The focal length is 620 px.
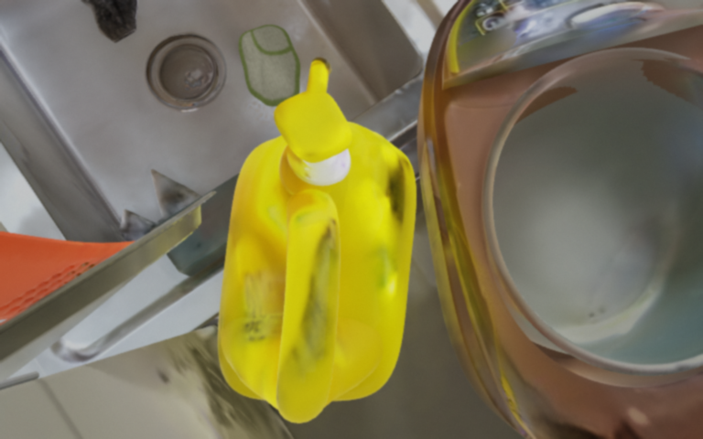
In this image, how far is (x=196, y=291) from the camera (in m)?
0.610

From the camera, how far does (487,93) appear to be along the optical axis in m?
0.448

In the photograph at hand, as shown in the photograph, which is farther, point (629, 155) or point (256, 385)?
point (629, 155)

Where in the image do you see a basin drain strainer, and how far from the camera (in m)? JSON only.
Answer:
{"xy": [194, 74], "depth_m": 0.931}

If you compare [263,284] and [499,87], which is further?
[499,87]

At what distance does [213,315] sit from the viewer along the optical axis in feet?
1.997

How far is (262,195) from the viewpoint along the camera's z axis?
0.363 metres

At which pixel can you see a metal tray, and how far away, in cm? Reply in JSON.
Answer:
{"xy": [86, 294], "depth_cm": 25.9}

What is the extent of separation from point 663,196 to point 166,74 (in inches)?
27.10

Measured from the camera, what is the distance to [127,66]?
35.17 inches

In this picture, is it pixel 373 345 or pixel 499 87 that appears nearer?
pixel 373 345

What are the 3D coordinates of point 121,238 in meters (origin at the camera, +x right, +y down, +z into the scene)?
(-0.304, 0.025, 0.818)

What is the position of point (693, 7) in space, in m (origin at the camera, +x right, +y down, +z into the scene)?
(0.237, -0.147, 0.430)

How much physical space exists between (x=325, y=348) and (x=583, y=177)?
1.265ft

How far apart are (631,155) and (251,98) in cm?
52.7

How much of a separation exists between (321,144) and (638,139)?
39.0 centimetres

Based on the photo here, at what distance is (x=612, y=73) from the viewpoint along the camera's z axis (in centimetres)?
47.7

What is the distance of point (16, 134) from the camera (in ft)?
2.244

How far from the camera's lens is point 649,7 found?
426mm

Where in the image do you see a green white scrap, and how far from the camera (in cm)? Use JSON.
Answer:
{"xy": [272, 67], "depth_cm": 87.3}
